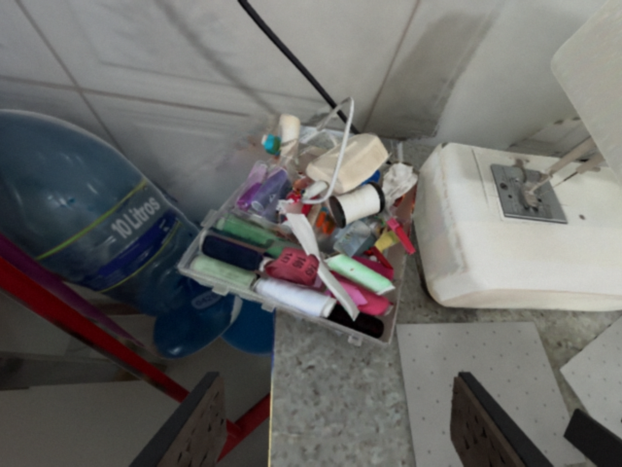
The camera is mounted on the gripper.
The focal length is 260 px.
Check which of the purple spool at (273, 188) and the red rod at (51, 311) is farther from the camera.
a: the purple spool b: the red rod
b
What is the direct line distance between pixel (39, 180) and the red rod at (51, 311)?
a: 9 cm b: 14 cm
b
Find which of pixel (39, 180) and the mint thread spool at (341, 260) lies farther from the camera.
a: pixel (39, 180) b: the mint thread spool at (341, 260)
a
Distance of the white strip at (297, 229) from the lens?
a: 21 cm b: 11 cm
a
